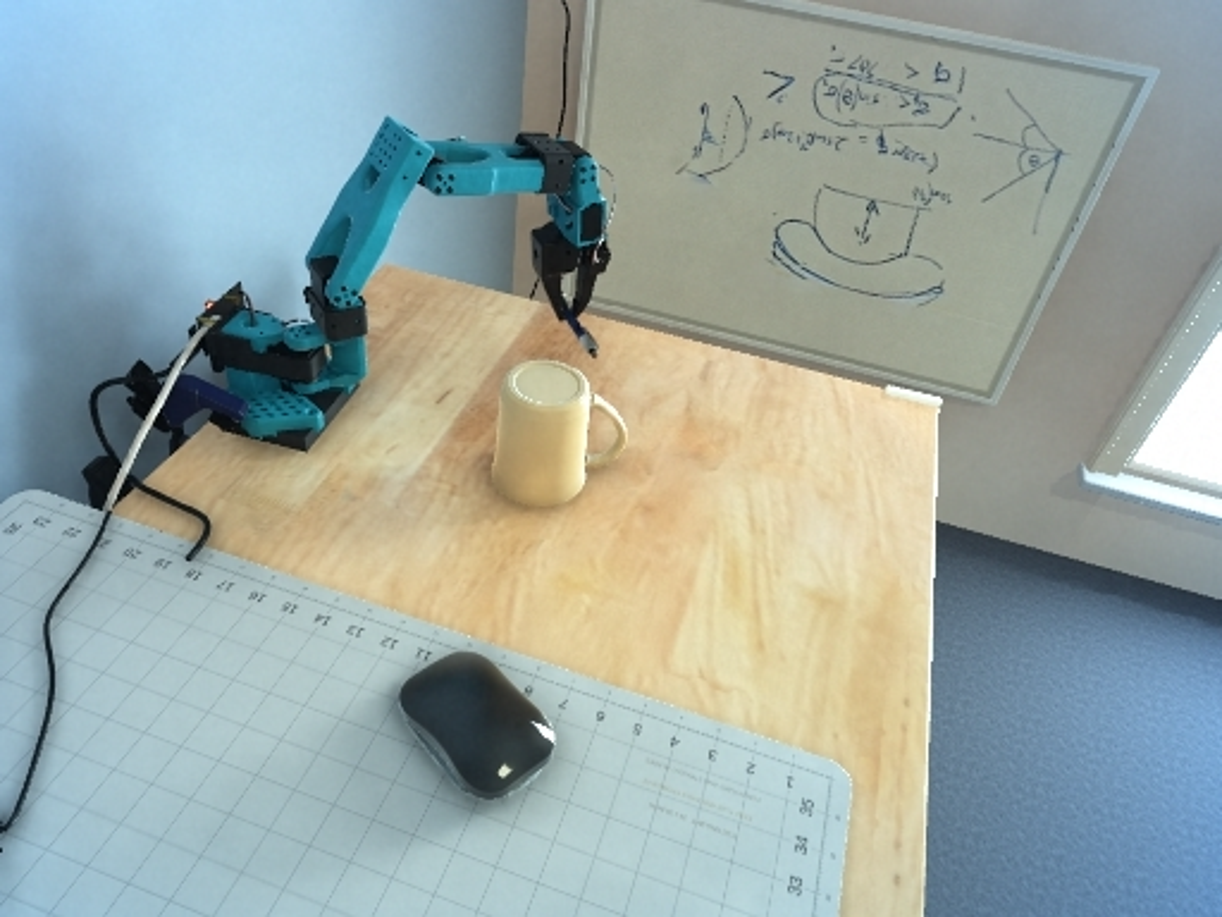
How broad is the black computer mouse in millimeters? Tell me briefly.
64 millimetres

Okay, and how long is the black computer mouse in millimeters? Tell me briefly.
That's around 101 millimetres.

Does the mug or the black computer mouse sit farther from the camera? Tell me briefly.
The farther one is the mug.

